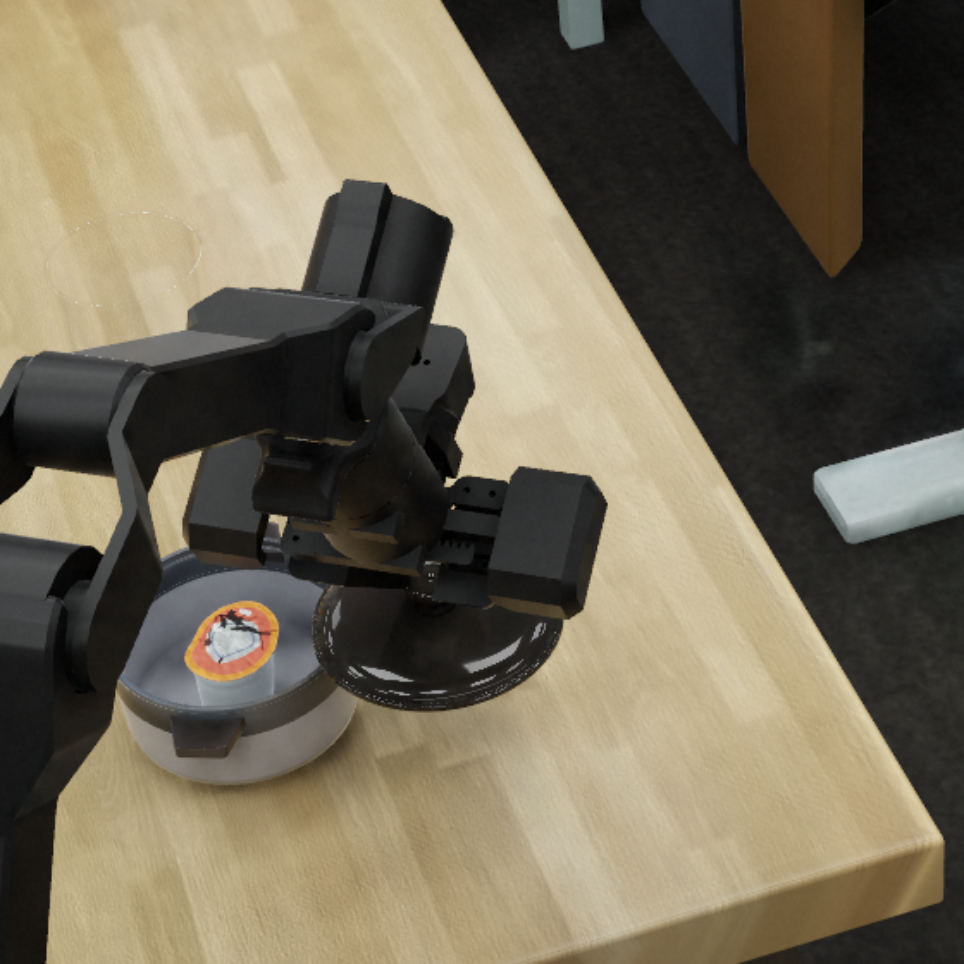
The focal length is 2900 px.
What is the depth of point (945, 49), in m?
3.13
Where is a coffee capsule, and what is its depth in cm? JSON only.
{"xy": [247, 648], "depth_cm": 142.3}
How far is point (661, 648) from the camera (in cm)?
146.1
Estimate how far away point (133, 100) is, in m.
1.91
